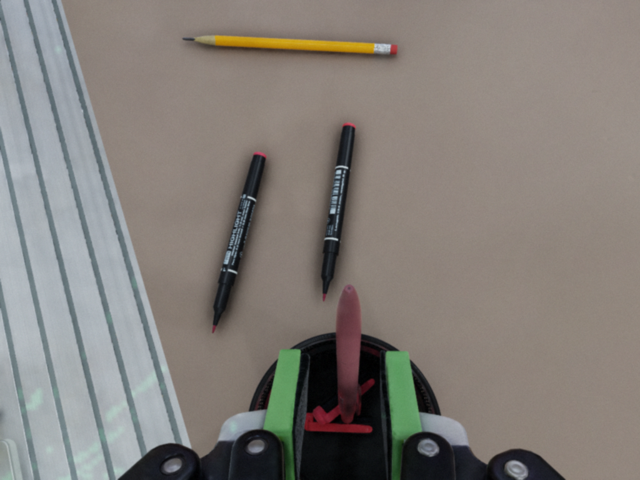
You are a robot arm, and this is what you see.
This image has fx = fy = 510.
(1) Straight-line distance, the black pen at (232,249) to the pencil at (352,47)? Give it in centimetres. Return JSON.
Solution: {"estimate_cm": 17.4}
(2) What's the camera's distance to the black pen at (232,249)? Give it in centimetres. Return JSON.
Solution: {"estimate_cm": 33.1}
(3) Tell me the distance from the camera to the marker at (339,174). Give it in centimetres. Return JSON.
Solution: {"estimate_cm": 34.3}
(4) I need to know which of the surface at (20,180) and the pencil at (352,47) is farther from the camera. Return JSON.
Solution: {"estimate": "surface at (20,180)"}
